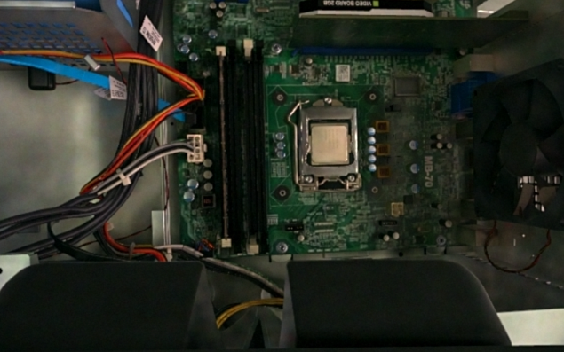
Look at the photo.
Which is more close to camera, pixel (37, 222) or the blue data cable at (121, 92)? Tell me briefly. It's pixel (37, 222).
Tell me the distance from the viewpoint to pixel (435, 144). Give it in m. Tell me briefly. I'd say 0.368 m.
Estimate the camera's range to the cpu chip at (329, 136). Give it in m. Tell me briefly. Roughly 0.359 m.
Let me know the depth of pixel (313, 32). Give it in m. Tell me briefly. Looks like 0.319 m.
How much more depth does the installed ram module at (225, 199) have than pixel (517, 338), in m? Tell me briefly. 0.088 m.
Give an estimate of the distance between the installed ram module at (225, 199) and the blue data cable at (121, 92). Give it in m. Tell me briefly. Close to 0.101 m.
